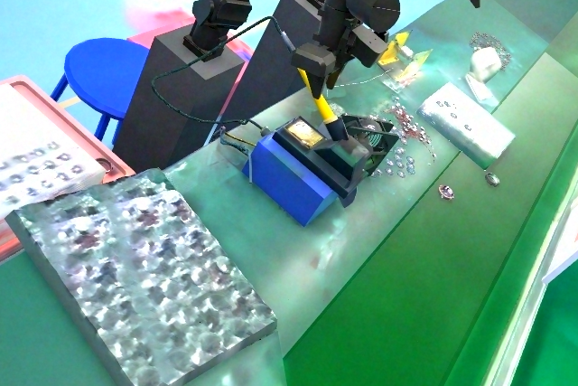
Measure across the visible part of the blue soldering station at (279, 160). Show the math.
Actual span: about 18.9 cm
Edge pixels: (261, 130), (313, 218)
Span in pixels = sqrt((313 - 261)^2 + (218 - 130)^2) = 102 px
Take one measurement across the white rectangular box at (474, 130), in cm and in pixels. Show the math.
Actual span: about 22.6 cm
Edge pixels: (431, 95), (501, 153)
Span in pixels = sqrt((501 - 431)^2 + (153 - 95)^2) = 91 px
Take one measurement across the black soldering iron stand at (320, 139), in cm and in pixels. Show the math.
Actual span: about 16.4 cm
Edge pixels: (295, 118), (365, 177)
Span in pixels = sqrt((365 - 295)^2 + (177 - 118)^2) = 92 px
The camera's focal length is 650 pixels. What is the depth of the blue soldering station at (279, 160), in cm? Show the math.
Distance = focal length * actual span / span in pixels = 650 * 18.9 / 102 = 120.4 cm
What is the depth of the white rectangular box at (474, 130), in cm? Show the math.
Distance = focal length * actual span / span in pixels = 650 * 22.6 / 91 = 161.4 cm
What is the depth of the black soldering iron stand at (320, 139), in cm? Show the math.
Distance = focal length * actual span / span in pixels = 650 * 16.4 / 92 = 115.9 cm
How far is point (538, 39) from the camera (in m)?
2.408
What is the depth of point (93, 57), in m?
1.640
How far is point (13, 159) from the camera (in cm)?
112.2
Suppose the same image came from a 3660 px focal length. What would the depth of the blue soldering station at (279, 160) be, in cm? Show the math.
Distance = focal length * actual span / span in pixels = 3660 * 18.9 / 102 = 678.2 cm
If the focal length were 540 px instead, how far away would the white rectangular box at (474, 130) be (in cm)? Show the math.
Distance = focal length * actual span / span in pixels = 540 * 22.6 / 91 = 134.1 cm
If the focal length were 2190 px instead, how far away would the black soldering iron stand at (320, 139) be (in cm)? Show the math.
Distance = focal length * actual span / span in pixels = 2190 * 16.4 / 92 = 390.4 cm
